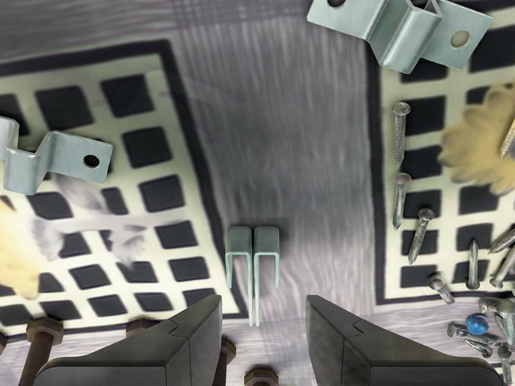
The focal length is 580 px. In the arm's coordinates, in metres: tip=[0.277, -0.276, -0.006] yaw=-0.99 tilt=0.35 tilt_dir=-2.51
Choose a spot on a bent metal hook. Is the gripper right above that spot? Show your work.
Bent metal hook: pixel (264, 247)
Where the gripper would land: (261, 243)
Error right in the picture: about 0.001 m
Error up in the picture: about 0.010 m
Picture right, in the arm's axes = (cos(yaw), sin(yaw)) = (cos(-0.99), sin(-0.99)) = (0.549, -0.836)
Picture up, in the arm's axes = (-sin(yaw), cos(yaw)) = (0.836, 0.549)
Move = error right * picture right + error up * picture up = 0.001 * (0.549, -0.836) + 0.010 * (0.836, 0.549) = (0.009, 0.005) m
Goal = tip + move = (0.277, -0.276) + (0.009, 0.005) = (0.286, -0.271) m
Length of the move = sqrt(0.009^2 + 0.005^2) = 0.010 m
Lined up (within 0.02 m)? 0.010 < 0.02, so yes
